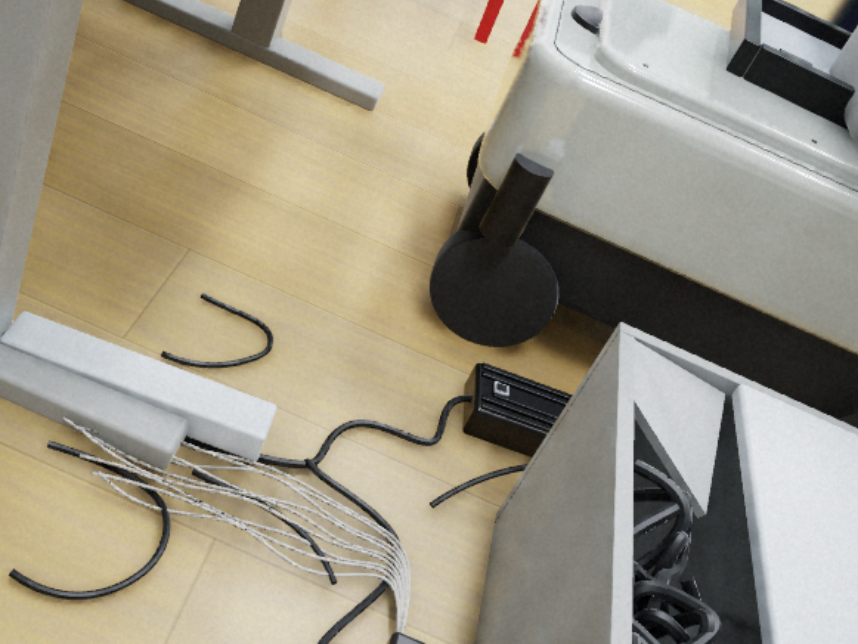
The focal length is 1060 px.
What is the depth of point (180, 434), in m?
1.006
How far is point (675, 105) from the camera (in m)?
1.161
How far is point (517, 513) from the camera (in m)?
1.026
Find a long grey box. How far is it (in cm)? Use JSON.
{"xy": [115, 370], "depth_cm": 102.7}
